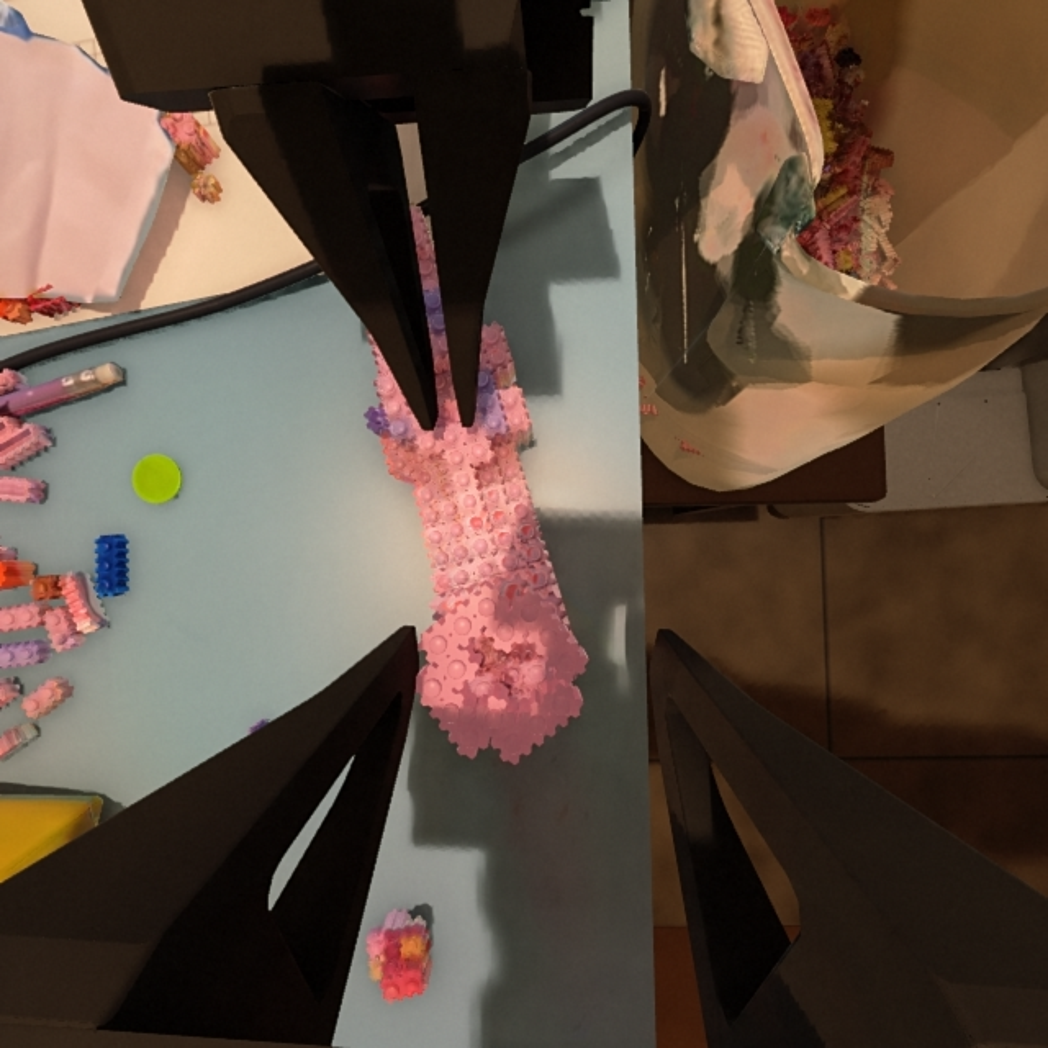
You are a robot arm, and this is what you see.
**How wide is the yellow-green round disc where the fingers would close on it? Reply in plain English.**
Roughly 1.9 centimetres.

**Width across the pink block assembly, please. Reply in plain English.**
Looks like 3.7 centimetres.

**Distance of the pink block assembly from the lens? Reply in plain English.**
11.5 centimetres, roughly.

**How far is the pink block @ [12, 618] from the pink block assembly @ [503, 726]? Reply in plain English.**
Just about 20.3 centimetres.

